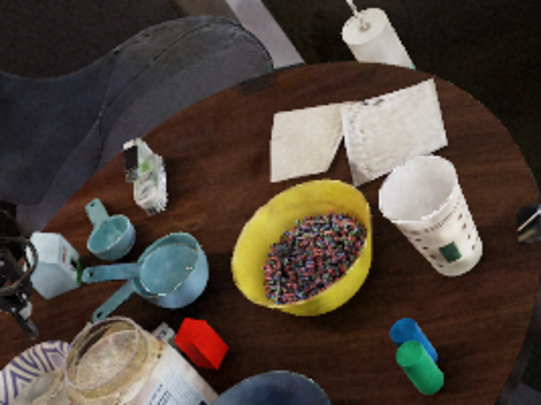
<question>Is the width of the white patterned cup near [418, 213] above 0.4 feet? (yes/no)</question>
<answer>No.</answer>
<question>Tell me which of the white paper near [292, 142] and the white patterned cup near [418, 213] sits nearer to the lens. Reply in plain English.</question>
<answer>the white patterned cup</answer>
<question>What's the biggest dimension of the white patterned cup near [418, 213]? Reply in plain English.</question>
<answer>Somewhere around 0.4 feet.</answer>
